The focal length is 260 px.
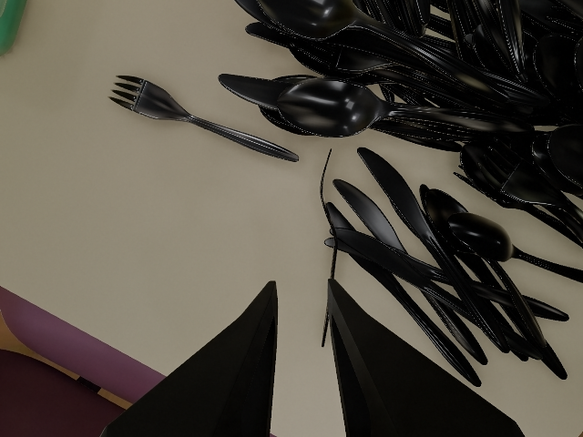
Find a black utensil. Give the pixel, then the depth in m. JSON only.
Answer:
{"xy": [401, 69], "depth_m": 0.147}

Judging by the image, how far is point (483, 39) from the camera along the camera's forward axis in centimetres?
14.7

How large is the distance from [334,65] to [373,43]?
0.073ft

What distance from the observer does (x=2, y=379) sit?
0.46 metres

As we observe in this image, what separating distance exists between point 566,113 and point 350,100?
0.442 feet

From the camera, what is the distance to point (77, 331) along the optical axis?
515mm

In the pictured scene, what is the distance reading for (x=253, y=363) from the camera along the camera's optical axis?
68 millimetres

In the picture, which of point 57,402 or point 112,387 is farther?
point 112,387

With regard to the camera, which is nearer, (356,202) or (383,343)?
(383,343)

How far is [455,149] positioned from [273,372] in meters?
0.18

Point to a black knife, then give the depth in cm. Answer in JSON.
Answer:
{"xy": [386, 259], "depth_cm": 18.8}

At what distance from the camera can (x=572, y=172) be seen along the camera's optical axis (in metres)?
0.14

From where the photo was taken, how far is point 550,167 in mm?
145

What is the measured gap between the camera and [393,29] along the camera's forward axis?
12.6cm

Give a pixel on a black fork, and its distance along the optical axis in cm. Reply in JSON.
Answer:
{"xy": [324, 207], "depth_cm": 17.0}

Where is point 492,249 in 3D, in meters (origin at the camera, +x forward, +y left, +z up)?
(0.172, -0.132, -0.021)

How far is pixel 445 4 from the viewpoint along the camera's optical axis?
0.17 metres

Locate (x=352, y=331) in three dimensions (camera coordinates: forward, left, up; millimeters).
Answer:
(69, -16, -30)
